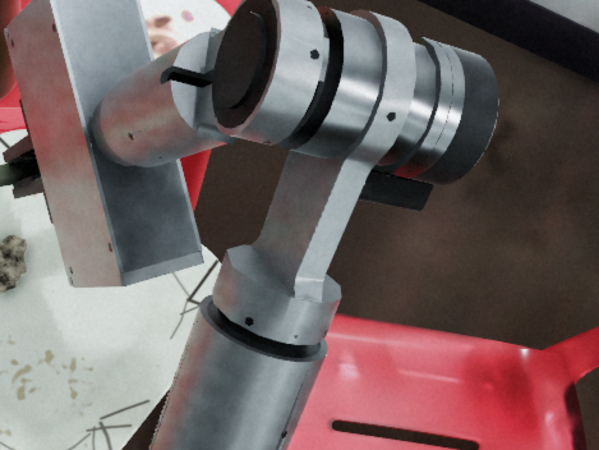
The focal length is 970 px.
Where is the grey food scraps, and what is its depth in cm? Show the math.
Pixel: (1, 253)
Edge pixels: (8, 235), (8, 290)
Size in the image = 290 − 235 = 55 px
Real size ≈ 4.0 cm
Depth = focal length × real size ÷ size in the image = 970 × 4.0 ÷ 55 = 70.5 cm
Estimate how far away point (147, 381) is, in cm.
64.3
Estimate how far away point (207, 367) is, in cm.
36.6
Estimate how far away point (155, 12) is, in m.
0.775
